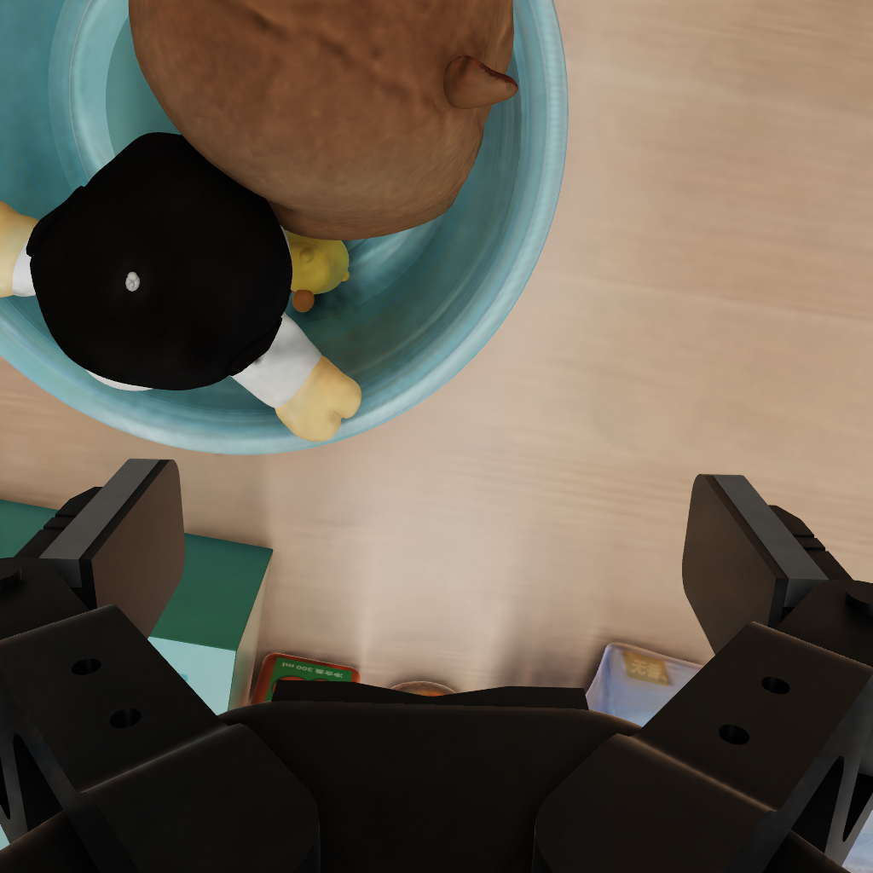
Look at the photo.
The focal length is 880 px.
finger-to-spot at x=256, y=535 gap:
331 mm.
L/R offset from the jaws to the spot at x=606, y=698:
88 mm to the right.
L/R of the spot at x=855, y=463 w.r.t. gripper:
Right.
the spot at x=606, y=698 distance along gripper axis:
247 mm.
fingers to the spot at x=855, y=463 forward along the tool axis:
282 mm.
